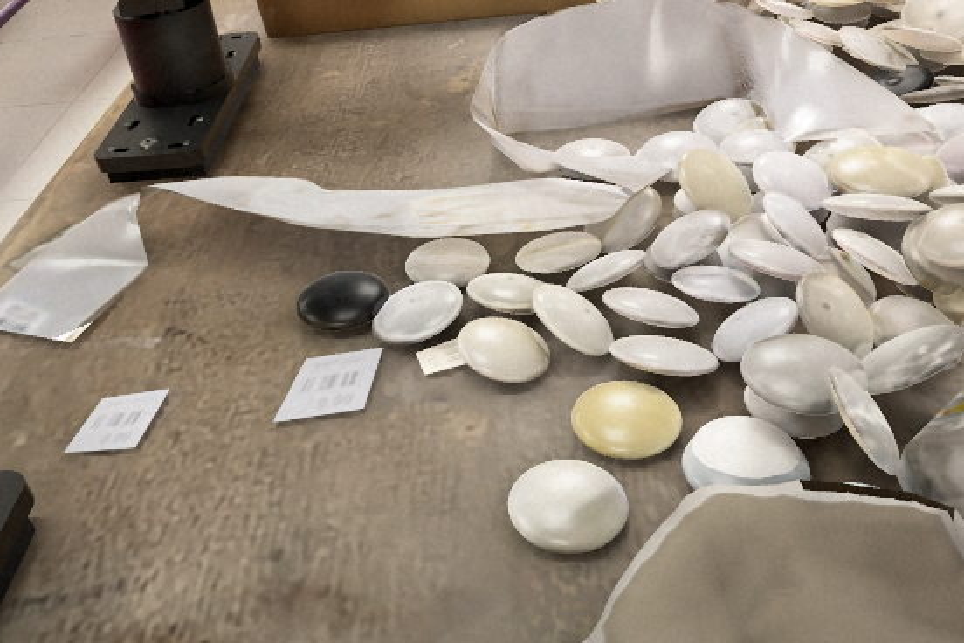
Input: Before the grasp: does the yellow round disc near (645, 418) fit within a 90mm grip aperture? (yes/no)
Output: yes
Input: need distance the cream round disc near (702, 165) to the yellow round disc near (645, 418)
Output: about 147mm
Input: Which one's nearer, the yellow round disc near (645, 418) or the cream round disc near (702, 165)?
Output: the yellow round disc
